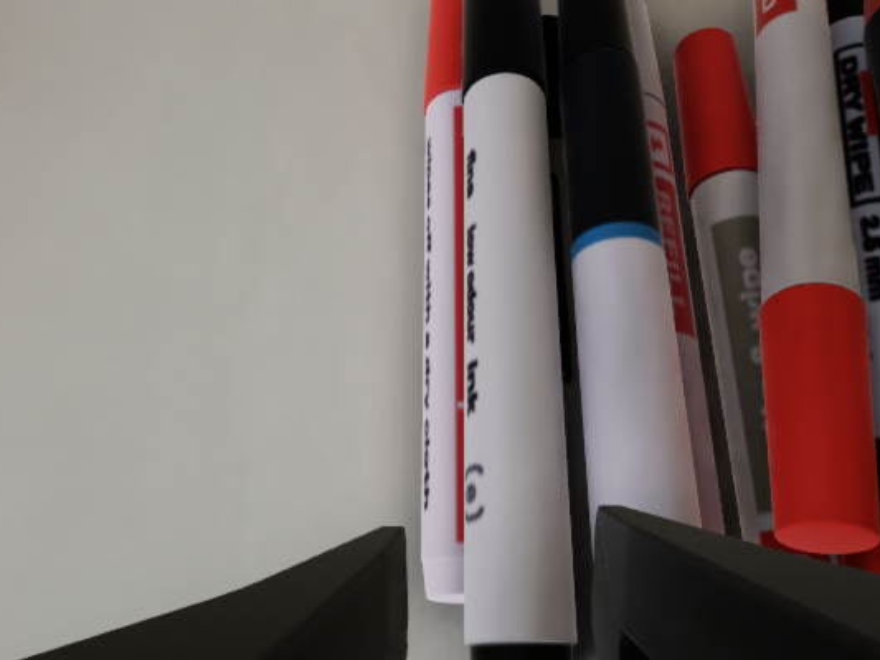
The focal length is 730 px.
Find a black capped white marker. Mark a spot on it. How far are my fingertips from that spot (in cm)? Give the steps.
Where the fingertips would meet: at (499, 573), depth ≈ 8.1 cm
Black capped white marker: at (514, 419), depth ≈ 10.7 cm
Ahead = object depth − fingertip depth = 10.7 − 8.1 = 2.6 cm
Right of the fingertips ≈ 0.3 cm
Down from the fingertips ≈ -1.5 cm
Total distance = √(ahead² + right² + down²) = √(2.6² + 0.3² + (-1.5)²) = 3.0 cm
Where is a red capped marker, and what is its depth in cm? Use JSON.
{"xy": [793, 233], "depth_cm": 12.1}
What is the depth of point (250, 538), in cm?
12.8
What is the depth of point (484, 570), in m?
0.101
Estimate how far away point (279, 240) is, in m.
0.153
